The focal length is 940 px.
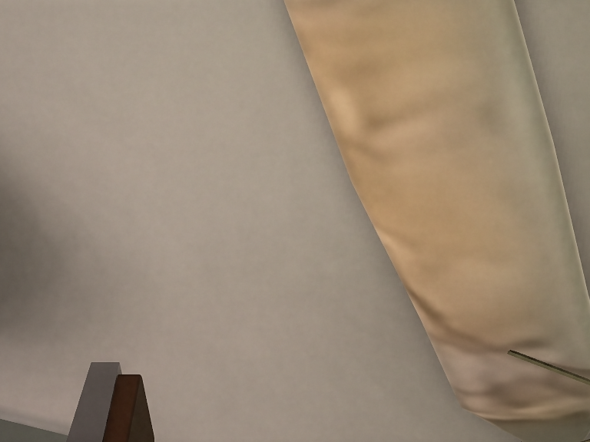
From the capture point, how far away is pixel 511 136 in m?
0.141

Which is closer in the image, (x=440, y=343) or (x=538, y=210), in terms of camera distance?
(x=538, y=210)

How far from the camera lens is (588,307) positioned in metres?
0.167

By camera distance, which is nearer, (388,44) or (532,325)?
(388,44)

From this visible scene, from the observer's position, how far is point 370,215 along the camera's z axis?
0.512ft

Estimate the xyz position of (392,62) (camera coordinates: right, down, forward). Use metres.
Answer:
(0.014, -0.023, 0.135)

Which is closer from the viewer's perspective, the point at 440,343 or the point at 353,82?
the point at 353,82

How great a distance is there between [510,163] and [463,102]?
13 mm

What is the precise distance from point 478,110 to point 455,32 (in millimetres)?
13

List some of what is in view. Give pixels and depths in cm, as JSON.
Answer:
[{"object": "thin olive-brown strip", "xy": [548, 365], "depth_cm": 17.3}]

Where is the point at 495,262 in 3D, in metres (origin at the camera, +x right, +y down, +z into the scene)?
(0.034, 0.007, 0.157)

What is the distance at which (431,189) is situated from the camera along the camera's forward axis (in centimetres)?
14.8

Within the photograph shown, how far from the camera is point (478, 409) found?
18.9 centimetres

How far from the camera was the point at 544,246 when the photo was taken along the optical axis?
155 millimetres

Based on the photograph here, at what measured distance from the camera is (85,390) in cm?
12.2

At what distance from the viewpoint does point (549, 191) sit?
0.149 meters

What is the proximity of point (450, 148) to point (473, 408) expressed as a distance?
0.224 feet
